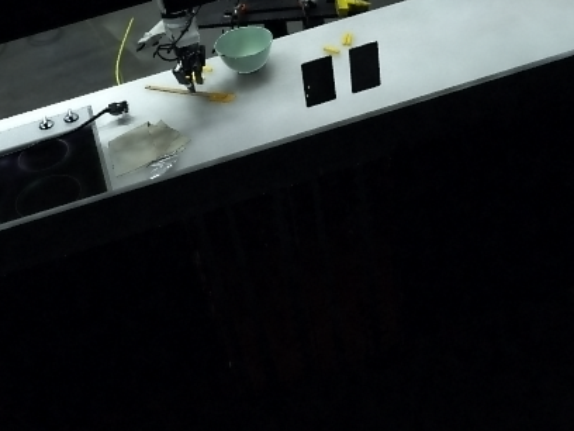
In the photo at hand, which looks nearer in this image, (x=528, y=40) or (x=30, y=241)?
(x=30, y=241)

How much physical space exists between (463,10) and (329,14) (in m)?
0.410

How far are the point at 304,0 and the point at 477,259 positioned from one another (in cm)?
95.1

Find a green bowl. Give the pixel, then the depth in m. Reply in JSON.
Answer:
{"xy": [241, 42], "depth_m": 2.423}

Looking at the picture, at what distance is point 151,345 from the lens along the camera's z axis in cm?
235.7

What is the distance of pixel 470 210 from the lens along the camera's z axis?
2.304 metres

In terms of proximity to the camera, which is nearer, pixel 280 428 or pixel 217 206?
pixel 217 206

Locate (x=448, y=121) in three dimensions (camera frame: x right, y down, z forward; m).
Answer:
(0.391, -0.228, 2.057)

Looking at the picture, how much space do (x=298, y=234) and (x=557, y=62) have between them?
0.756 m

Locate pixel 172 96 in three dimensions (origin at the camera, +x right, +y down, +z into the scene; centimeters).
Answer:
(-32.5, -33.7, 235.0)

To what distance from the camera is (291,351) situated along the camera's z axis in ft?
7.991

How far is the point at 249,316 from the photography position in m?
2.290

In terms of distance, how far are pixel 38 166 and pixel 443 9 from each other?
1.257 meters

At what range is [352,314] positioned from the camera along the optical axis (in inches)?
95.08

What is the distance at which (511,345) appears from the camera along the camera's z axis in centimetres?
264.8

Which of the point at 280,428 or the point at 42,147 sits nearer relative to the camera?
the point at 42,147

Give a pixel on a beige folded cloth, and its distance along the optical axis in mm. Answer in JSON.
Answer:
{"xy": [135, 142], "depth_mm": 2182}

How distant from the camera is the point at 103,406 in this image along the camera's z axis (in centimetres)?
245.5

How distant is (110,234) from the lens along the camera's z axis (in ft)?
6.427
